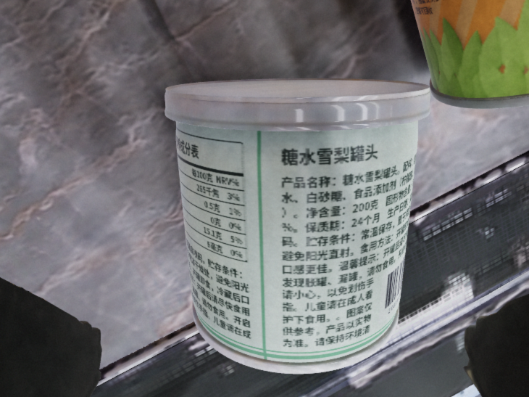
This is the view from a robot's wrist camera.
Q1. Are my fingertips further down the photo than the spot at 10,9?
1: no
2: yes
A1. 2

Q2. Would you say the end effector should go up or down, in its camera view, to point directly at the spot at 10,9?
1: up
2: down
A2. 1

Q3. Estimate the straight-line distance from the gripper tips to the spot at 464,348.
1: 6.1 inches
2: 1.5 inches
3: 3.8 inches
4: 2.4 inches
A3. 1

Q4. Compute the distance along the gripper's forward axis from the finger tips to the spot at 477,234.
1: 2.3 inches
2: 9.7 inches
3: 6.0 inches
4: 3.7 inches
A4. 4

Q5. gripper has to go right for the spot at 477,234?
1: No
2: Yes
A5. 2

